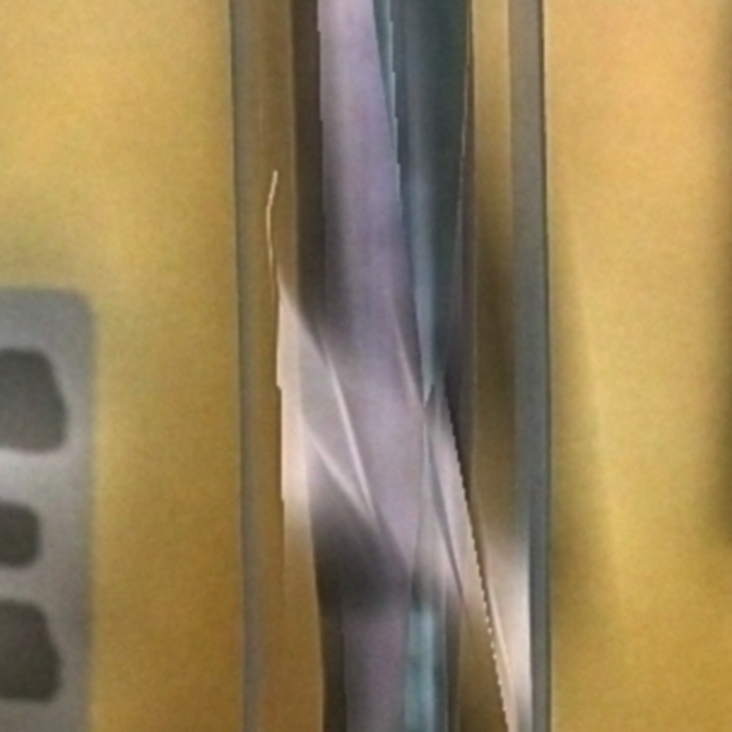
i need the depth for pixel <730, 422> 3.0 inches.
Judge whether pixel <718, 102> lies more than 7 inches away from the camera. No.
Distance of pixel <713, 148> from the lens? 3.0 inches.
distance camera pixel <687, 364> 3.0 inches.
